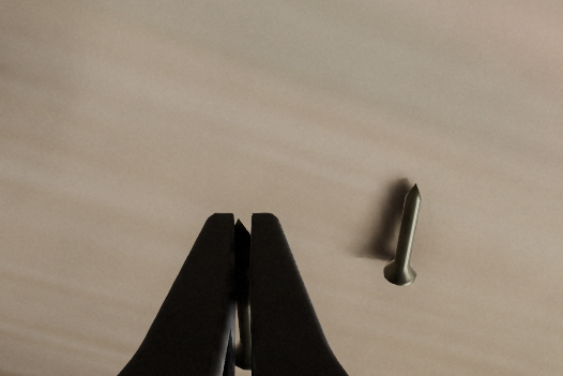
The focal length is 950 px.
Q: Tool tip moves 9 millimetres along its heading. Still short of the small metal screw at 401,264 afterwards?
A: yes
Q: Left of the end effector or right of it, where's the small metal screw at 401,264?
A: right
